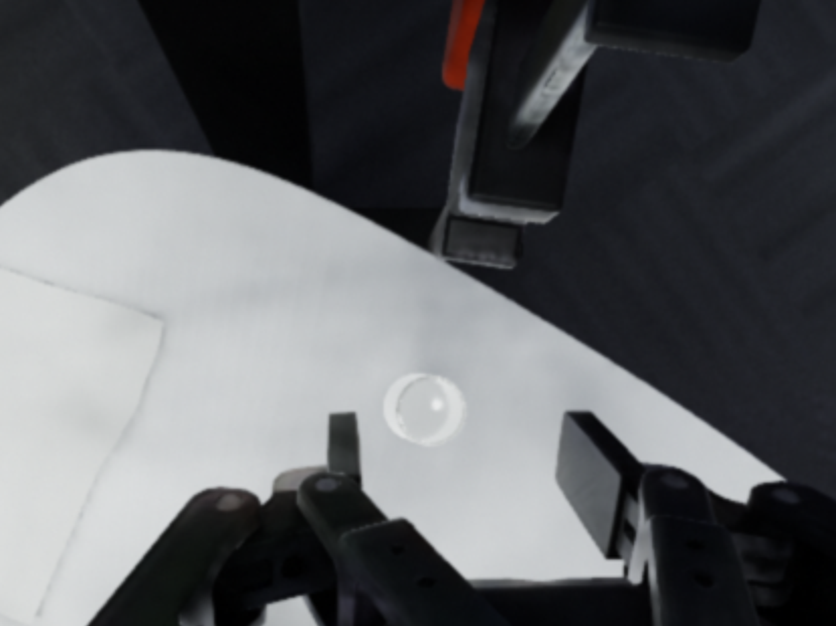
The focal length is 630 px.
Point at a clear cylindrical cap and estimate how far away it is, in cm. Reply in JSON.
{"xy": [427, 423], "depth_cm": 19.6}
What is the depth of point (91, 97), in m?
0.930
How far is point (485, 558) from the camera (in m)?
0.233
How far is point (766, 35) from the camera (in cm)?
94.7
